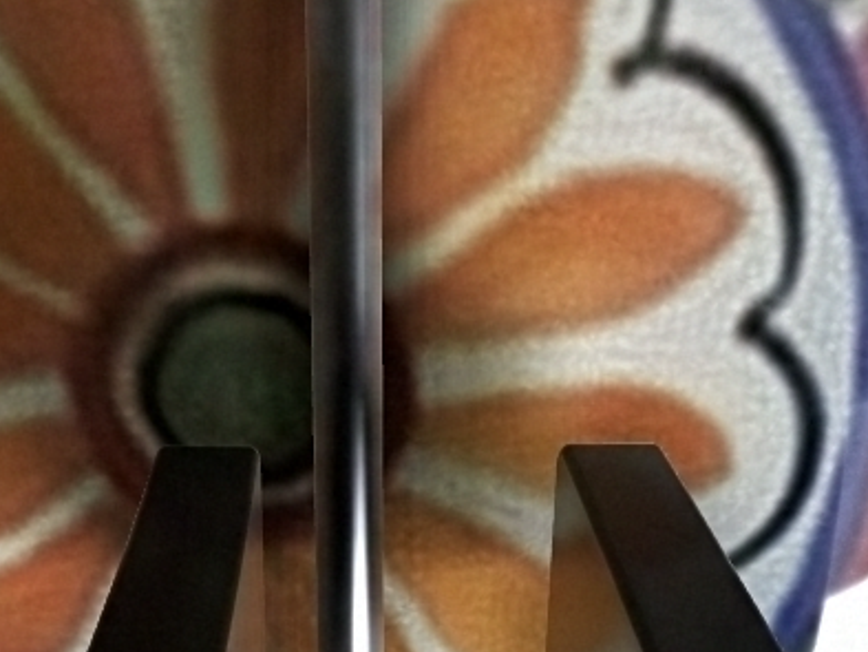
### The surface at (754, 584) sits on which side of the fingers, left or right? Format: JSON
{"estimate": "right"}

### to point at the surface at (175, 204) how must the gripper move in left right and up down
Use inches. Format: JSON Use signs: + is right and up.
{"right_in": -0.7, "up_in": 1.0}

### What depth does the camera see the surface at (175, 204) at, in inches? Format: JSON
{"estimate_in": 3.8}

